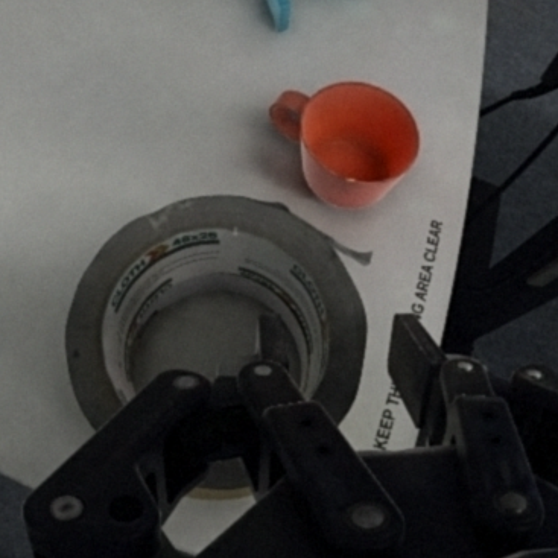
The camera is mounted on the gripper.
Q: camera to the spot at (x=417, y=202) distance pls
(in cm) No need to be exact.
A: Approximately 28 cm.
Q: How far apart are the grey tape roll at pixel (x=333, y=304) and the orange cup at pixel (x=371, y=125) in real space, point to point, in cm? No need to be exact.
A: Approximately 13 cm.
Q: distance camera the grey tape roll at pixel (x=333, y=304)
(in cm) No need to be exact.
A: Approximately 18 cm.
